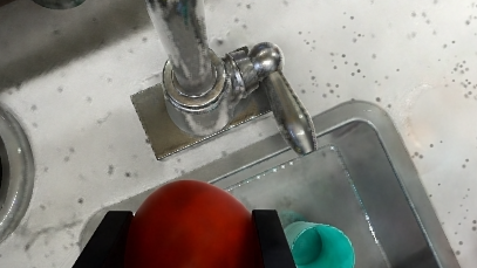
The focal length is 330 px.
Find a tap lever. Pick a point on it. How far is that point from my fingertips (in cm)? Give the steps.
Where the fingertips would meet: at (194, 242), depth ≈ 10.0 cm
Tap lever: at (268, 70), depth ≈ 20.2 cm
Forward = object depth − fingertip depth = 20.2 − 10.0 = 10.2 cm
Right of the fingertips ≈ 3.6 cm
Down from the fingertips ≈ -8.2 cm
Total distance = √(forward² + right² + down²) = √(10.2² + 3.6² + (-8.2)²) = 13.6 cm
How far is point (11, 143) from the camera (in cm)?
23.9
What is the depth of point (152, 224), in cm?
8.1
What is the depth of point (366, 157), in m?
0.276
